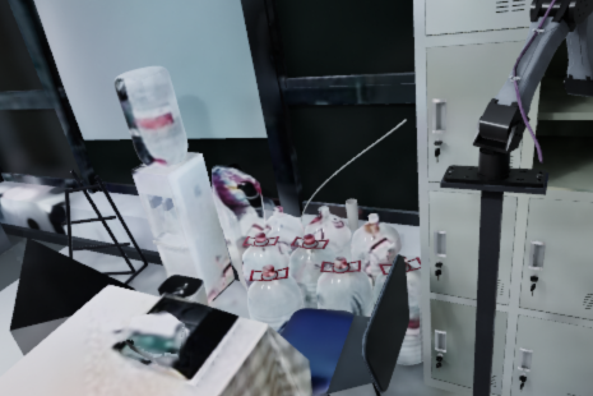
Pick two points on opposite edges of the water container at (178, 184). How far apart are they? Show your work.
Actual span ≈ 37.6 cm
Opposite edges: (139, 195), (207, 176)
Apparent span = √((207 − 139)² + (195 − 176)²) = 71 px
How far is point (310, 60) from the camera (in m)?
2.332
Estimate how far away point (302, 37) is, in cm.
229.1
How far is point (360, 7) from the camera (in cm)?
209.5
